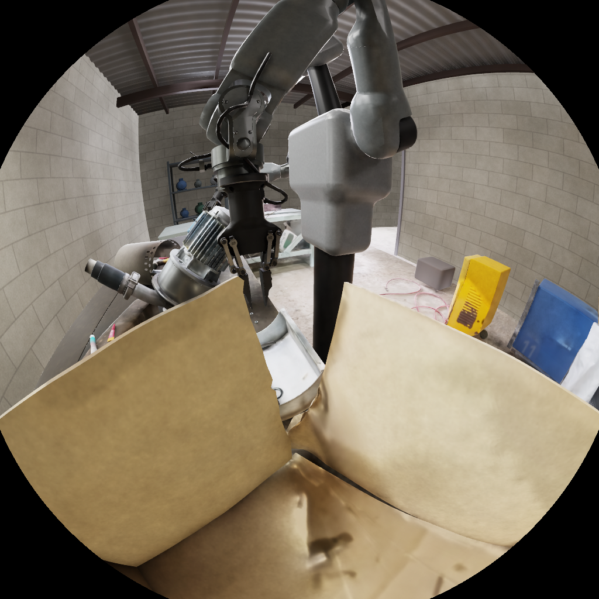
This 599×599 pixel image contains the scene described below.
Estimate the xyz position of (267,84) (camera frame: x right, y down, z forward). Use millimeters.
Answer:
(-43, -287, 201)

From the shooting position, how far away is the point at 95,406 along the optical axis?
0.094m

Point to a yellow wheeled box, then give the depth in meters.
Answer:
(488, 285), 1.313 meters

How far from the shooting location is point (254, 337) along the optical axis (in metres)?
0.198

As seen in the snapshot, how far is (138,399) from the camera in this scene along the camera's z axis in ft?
0.401

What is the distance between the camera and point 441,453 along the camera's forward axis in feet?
0.427

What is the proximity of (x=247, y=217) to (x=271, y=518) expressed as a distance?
38.1 cm

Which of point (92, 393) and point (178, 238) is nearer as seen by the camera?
point (92, 393)

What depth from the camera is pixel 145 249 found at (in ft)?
2.208

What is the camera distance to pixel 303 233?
26.96 inches

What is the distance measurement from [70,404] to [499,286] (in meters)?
2.095

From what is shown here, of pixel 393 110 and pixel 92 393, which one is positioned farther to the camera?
pixel 393 110

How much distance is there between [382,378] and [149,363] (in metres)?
0.177

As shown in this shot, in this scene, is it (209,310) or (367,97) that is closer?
(209,310)

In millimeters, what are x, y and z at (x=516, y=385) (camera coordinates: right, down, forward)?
(136, 54, 87)

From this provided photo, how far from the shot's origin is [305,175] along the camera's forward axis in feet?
1.767

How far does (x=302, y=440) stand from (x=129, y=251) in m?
0.879

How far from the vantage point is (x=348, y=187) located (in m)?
0.448
